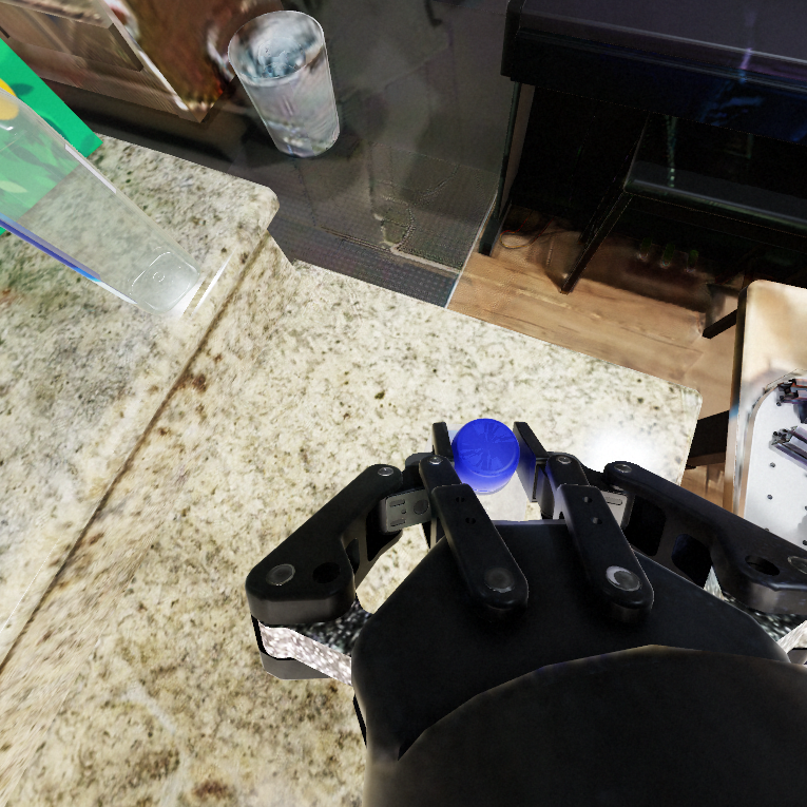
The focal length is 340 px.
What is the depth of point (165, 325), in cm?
29.1
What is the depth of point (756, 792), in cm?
2.7
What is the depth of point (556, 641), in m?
0.064
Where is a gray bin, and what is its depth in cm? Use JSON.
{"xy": [274, 62], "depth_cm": 137.2}
